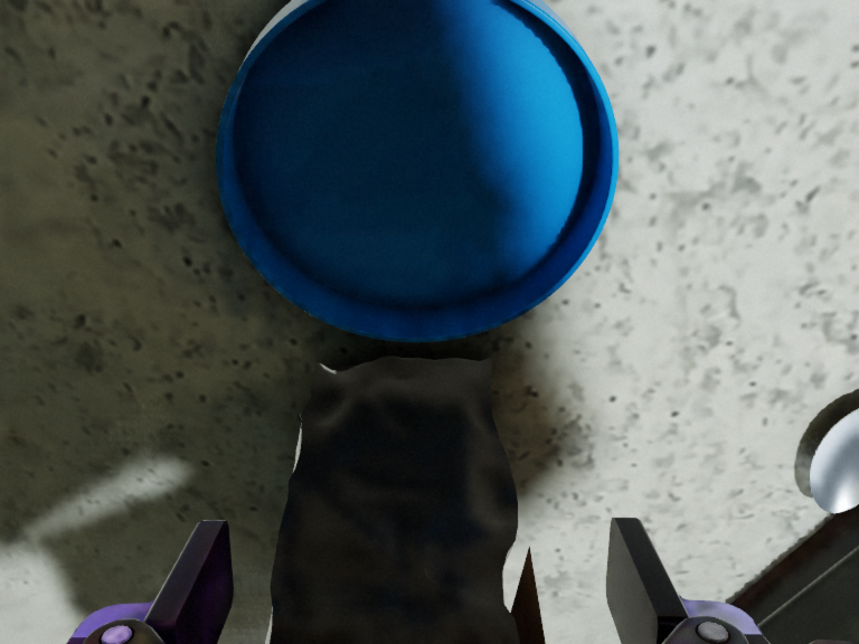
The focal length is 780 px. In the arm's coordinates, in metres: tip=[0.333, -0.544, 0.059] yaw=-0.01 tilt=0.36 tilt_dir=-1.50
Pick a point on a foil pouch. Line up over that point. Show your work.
Foil pouch: at (399, 464)
Spot straight below the gripper: (419, 500)
Gap right in the picture ≈ -0.005 m
Gap up in the picture ≈ 0.002 m
Picture right, in the arm's axes = (cos(yaw), sin(yaw)) = (cos(-0.01), sin(-0.01)) = (1.000, -0.010)
Picture up, in the arm's axes = (-sin(yaw), cos(yaw)) = (0.010, 1.000)
Move = gap right * picture right + gap up * picture up = -0.005 * (1.000, -0.010) + 0.002 * (0.010, 1.000) = (-0.005, 0.002) m
New position = tip + move = (0.333, -0.544) + (-0.005, 0.002) = (0.328, -0.542) m
Distance to move = sqrt((-0.005)^2 + 0.002^2) = 0.005 m
Lined up to begin with (within 0.02 m)? 0.005 < 0.02, so yes
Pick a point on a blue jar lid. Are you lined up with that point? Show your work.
Blue jar lid: at (318, 169)
Spot straight below the gripper: (419, 500)
Gap right in the picture ≈ -0.024 m
Gap up in the picture ≈ 0.066 m
Picture right, in the arm's axes = (cos(yaw), sin(yaw)) = (cos(-0.01), sin(-0.01)) = (1.000, -0.010)
Picture up, in the arm's axes = (-sin(yaw), cos(yaw)) = (0.010, 1.000)
Move = gap right * picture right + gap up * picture up = -0.024 * (1.000, -0.010) + 0.066 * (0.010, 1.000) = (-0.023, 0.066) m
New position = tip + move = (0.333, -0.544) + (-0.023, 0.066) = (0.310, -0.478) m
Distance to move = sqrt((-0.023)^2 + 0.066^2) = 0.070 m
Lined up (within 0.02 m)? 0.070 >= 0.02, so no
